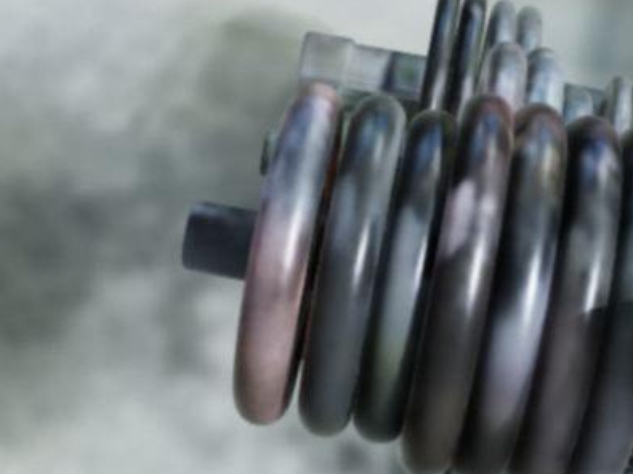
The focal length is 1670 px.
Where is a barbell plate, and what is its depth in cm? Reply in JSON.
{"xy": [289, 250], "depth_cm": 52.9}
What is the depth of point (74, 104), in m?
1.671
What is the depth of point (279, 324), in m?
0.533
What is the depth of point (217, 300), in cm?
162.0
